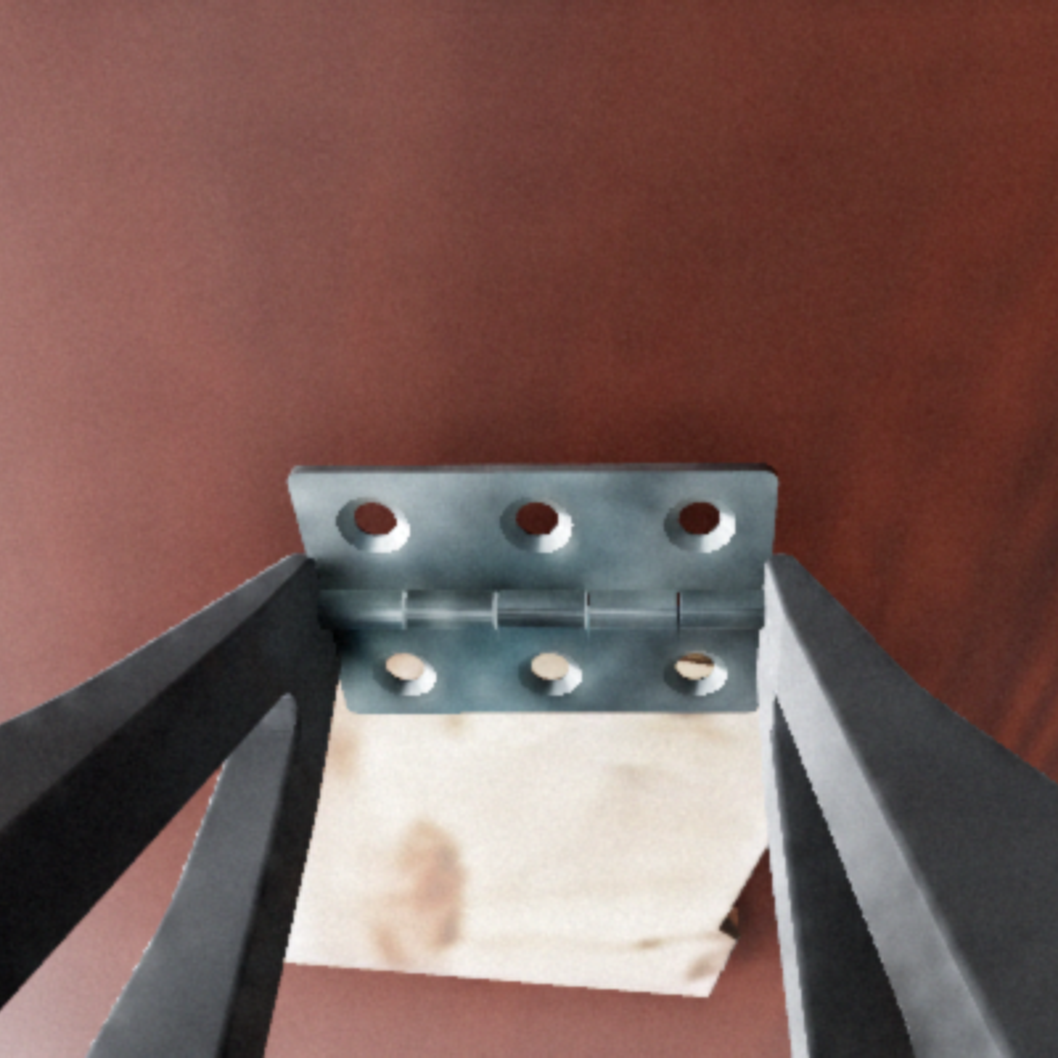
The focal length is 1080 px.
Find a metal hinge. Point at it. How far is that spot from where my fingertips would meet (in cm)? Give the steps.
Where the fingertips would meet: at (546, 602), depth ≈ 11.4 cm
Metal hinge: at (466, 580), depth ≈ 10.9 cm
Forward = object depth - fingertip depth = 10.9 - 11.4 = -0.5 cm
Right of the fingertips ≈ -0.8 cm
Down from the fingertips ≈ -0.3 cm
Total distance = √(forward² + right² + down²) = √((-0.5)² + (-0.8)² + (-0.3)²) = 1.0 cm
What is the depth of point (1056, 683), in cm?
15.2
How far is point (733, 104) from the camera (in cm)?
10.2
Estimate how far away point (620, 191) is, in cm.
10.8
